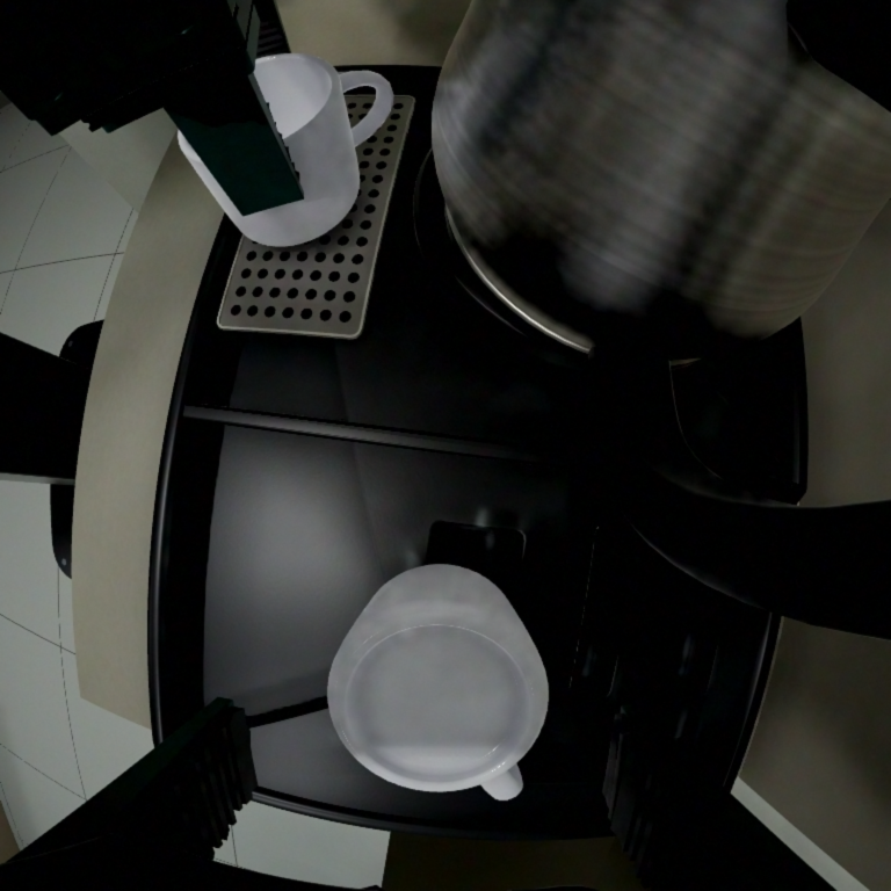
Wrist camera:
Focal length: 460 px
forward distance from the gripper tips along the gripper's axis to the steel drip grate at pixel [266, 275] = 10.2 centimeters.
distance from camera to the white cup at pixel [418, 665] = 11.7 centimeters.
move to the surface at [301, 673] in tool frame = Left: 6.6 centimeters / down: 3.4 centimeters / forward: 11.6 centimeters.
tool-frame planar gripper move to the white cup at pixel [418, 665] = Left: 0.3 centimeters / up: 1.0 centimeters.
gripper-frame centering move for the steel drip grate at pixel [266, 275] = Left: 8.0 centimeters / up: 15.6 centimeters.
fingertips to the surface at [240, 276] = 20.5 centimeters.
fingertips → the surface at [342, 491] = 14.0 centimeters.
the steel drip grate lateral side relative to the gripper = Left.
